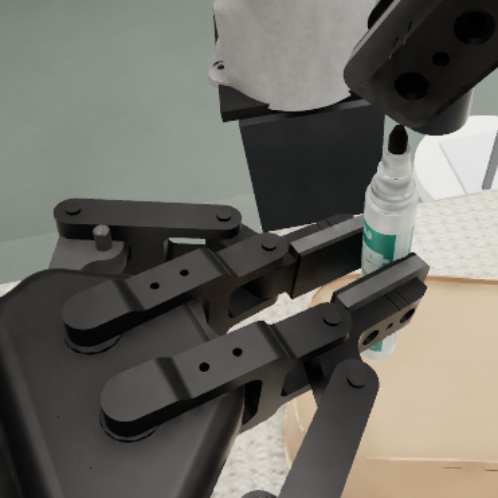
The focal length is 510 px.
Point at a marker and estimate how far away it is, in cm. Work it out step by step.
Position in the image: (392, 202)
Opposite edges: (365, 200), (418, 203)
Span in pixels = √((418 - 365)² + (203 - 200)²) = 53 px
Real span ≈ 1.5 cm
Distance = focal length × real span / span in pixels = 510 × 1.5 / 53 = 14.4 cm
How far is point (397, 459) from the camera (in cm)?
23.1
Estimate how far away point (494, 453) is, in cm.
23.3
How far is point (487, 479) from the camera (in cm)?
23.4
